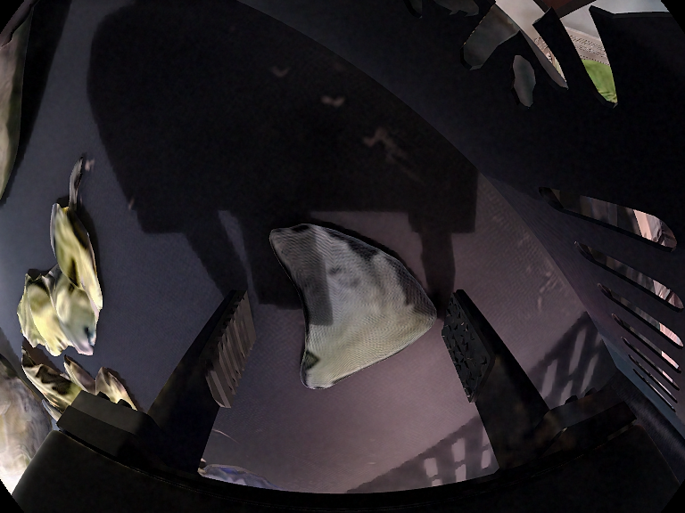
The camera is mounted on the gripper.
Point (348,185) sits 9.9 cm from the camera.
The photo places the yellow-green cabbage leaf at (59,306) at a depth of 10.7 cm.
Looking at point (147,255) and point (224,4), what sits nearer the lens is point (224,4).
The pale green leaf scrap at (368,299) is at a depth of 10.8 cm.
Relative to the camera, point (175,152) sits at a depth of 9.4 cm.
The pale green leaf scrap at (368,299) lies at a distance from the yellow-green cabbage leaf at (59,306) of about 18.2 cm.
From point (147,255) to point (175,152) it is 4.9 cm.
